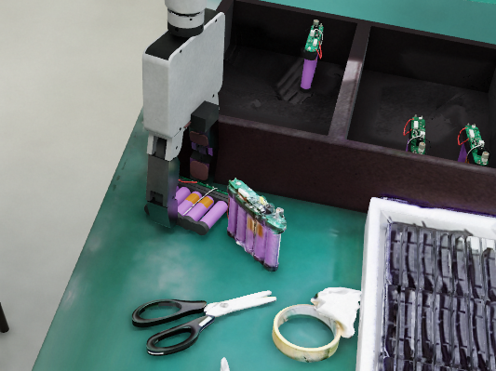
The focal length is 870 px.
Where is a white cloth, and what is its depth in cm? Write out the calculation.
Position in the image: (348, 298)
Endpoints: (315, 306), (356, 315)
Span in the image = sqrt((356 - 315)^2 + (315 - 306)^2) = 42 px
True span: about 5.5 cm
Depth = focal length * true span / span in the image = 870 * 5.5 / 42 = 113.9 cm
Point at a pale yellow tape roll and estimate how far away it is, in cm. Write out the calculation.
Position in the image: (280, 317)
Endpoints: (272, 327), (339, 338)
Span in the image = sqrt((339 - 272)^2 + (338 - 327)^2) = 68 px
True span: about 8.6 cm
Depth = focal length * true span / span in the image = 870 * 8.6 / 68 = 110.0 cm
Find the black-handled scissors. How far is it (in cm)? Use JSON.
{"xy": [209, 319], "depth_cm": 111.7}
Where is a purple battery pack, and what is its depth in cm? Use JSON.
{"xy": [249, 222], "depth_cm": 121.7}
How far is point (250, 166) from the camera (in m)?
1.35
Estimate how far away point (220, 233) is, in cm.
127.6
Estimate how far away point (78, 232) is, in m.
2.39
